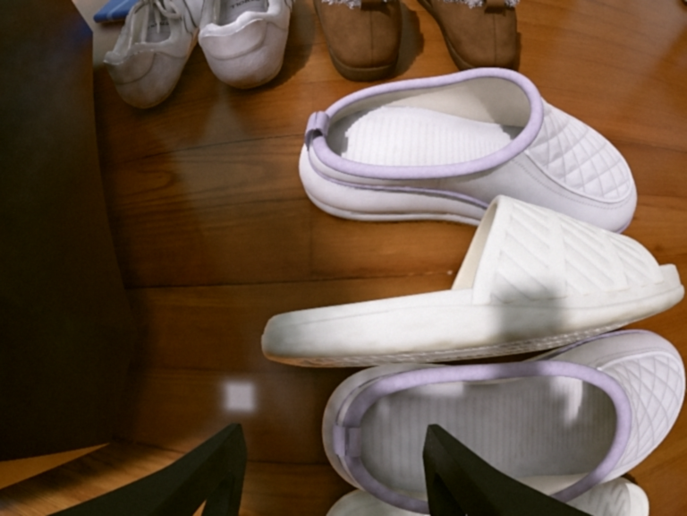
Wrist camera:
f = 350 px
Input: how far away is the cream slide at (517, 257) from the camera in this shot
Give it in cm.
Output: 14.9 centimeters
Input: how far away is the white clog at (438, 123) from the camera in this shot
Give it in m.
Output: 0.234 meters
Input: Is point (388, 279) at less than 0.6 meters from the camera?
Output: Yes
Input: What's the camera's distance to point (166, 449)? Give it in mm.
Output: 216 millimeters
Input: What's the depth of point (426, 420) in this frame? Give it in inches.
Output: 7.0 inches
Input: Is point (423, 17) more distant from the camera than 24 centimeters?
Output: Yes
